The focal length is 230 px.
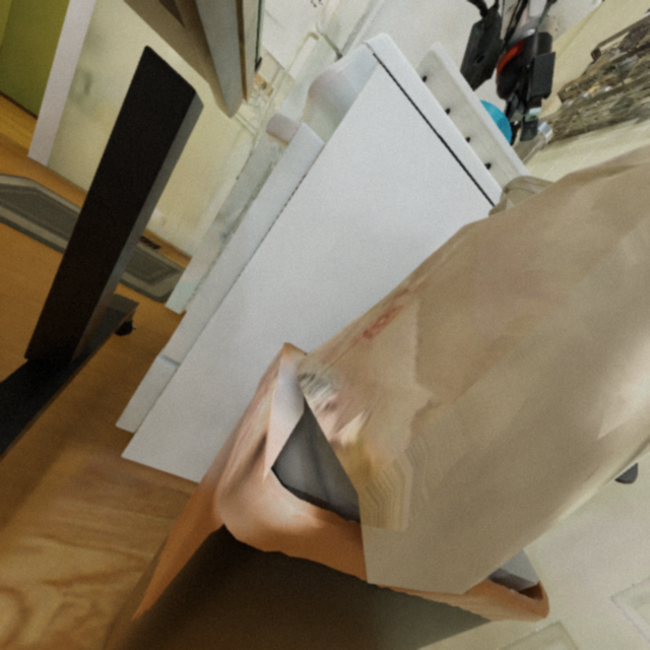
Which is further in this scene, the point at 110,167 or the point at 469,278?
the point at 110,167

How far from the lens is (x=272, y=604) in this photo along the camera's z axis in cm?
19.5

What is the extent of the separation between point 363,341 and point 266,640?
31.2 centimetres

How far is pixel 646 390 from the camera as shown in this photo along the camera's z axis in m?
0.146

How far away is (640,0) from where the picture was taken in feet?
2.633

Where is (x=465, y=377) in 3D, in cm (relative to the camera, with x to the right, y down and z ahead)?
(6.7, 2.5, 11.1)

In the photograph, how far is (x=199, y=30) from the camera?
0.797ft

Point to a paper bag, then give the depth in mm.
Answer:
(543, 416), 131 mm

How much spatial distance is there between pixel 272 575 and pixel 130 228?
0.499 m

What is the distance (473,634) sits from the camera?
0.440 m

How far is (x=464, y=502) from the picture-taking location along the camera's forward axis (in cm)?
13.0

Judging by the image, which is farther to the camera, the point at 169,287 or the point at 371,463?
the point at 169,287

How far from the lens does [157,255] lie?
138.8 cm

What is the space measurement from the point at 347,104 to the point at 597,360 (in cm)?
40.4

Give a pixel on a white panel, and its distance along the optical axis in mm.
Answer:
[251,168], 854 mm

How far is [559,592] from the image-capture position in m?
0.390

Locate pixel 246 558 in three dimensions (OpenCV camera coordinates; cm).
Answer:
(-5.6, 16.7, 16.6)

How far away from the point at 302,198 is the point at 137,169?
0.828 feet
